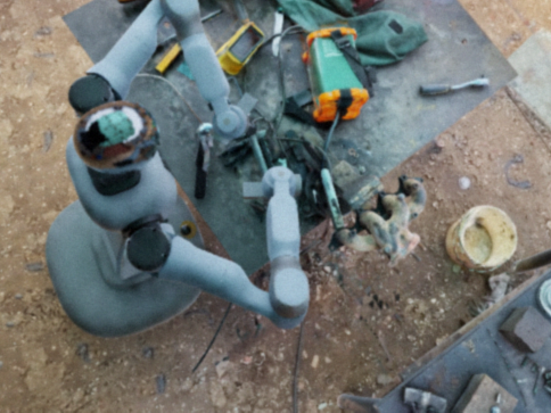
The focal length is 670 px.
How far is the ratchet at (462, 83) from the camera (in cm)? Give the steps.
Actual span ≈ 25.0 cm
Endpoints: (420, 92), (488, 79)
Span in the image = √((488 - 420)² + (92 - 79)²) = 69 px
Distance = focal length × actual span / span in the image = 670 × 25.0 / 69 = 242.8 cm
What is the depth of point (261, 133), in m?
2.17
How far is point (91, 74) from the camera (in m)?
1.69
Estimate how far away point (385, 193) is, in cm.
195.1
